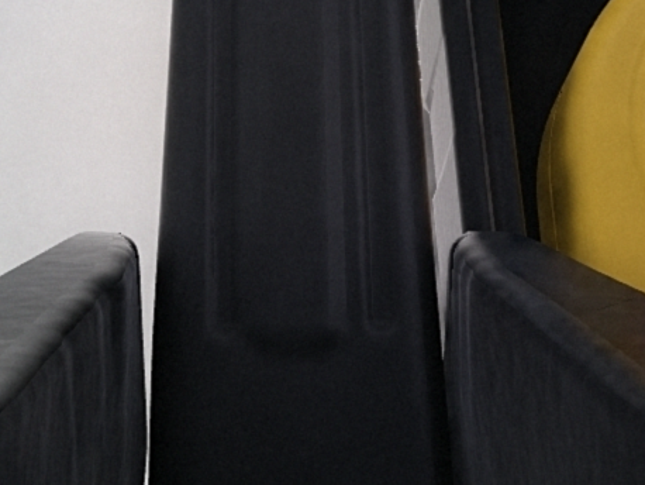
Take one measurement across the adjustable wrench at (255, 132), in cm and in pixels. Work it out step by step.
Real size ≈ 2.2 cm
Edges: (163, 132), (425, 132)
Size in the image = 425 - 163 = 262 px
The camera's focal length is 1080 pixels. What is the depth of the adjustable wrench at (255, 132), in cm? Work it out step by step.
Distance from the camera = focal length × real size / size in the image = 1080 × 2.2 / 262 = 9.1 cm
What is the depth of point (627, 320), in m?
0.063
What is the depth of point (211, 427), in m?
0.086
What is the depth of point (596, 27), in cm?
12.8
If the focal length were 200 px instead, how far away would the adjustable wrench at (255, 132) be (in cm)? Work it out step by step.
Distance from the camera = focal length × real size / size in the image = 200 × 2.2 / 262 = 1.7 cm
